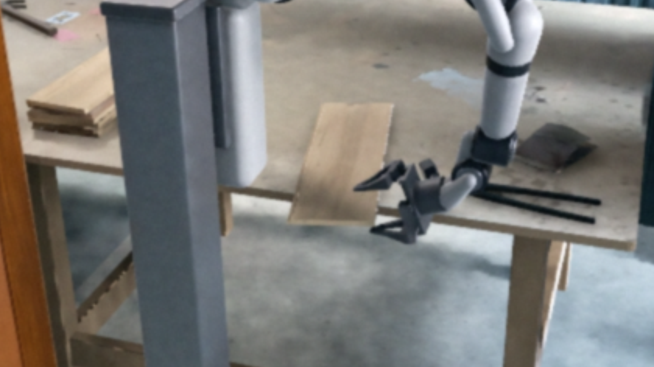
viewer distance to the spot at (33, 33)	8 ft
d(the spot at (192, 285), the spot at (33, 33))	4 ft
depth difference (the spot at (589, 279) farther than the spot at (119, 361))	2 ft
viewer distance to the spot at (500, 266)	10 ft
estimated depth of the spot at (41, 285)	7 ft
